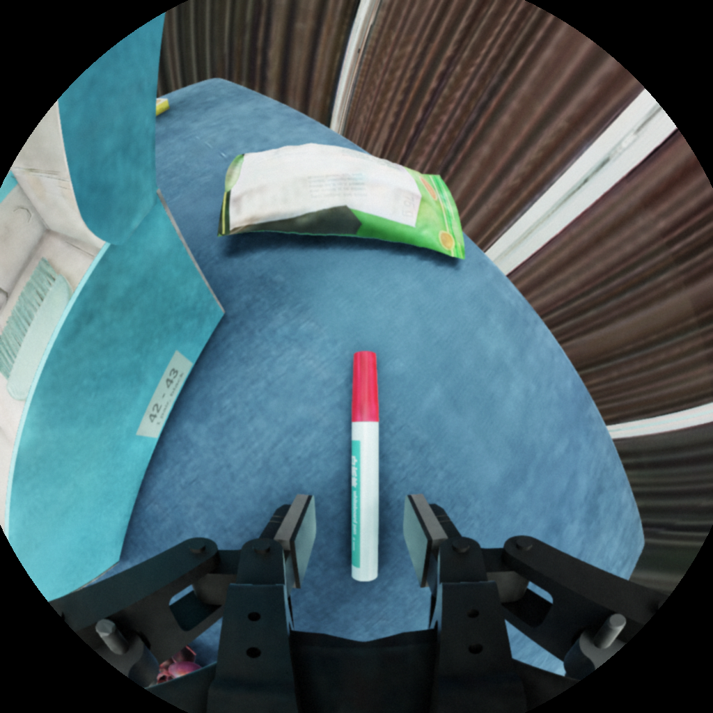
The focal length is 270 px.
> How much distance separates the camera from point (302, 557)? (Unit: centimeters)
7.4
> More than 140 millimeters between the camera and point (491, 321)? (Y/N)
Y
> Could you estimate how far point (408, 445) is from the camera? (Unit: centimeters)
16.4
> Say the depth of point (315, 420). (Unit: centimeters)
15.7
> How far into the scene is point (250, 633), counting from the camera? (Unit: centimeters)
2.6
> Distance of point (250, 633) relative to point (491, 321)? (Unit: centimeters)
23.6
